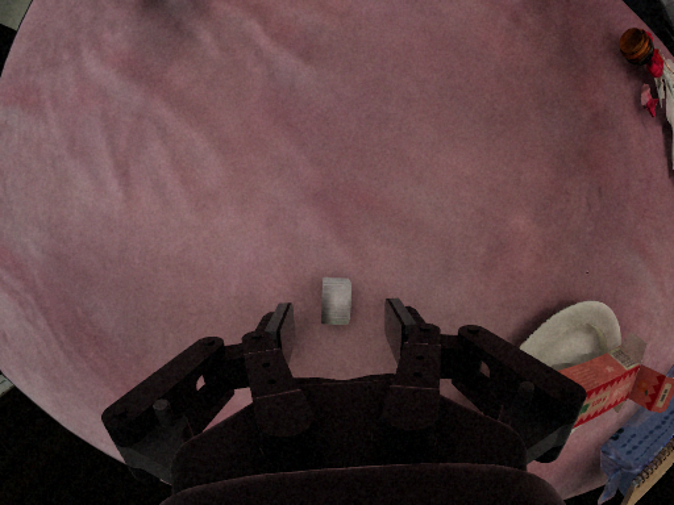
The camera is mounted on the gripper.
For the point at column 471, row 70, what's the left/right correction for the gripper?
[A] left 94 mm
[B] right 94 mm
B
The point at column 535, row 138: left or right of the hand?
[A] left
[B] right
B
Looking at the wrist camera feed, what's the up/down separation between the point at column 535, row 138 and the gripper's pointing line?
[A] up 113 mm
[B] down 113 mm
A
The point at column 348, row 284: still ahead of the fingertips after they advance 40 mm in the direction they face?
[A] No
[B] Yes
A
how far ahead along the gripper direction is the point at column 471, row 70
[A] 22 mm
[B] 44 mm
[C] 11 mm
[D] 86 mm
B
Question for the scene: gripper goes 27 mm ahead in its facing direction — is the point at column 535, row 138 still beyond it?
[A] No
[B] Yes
B
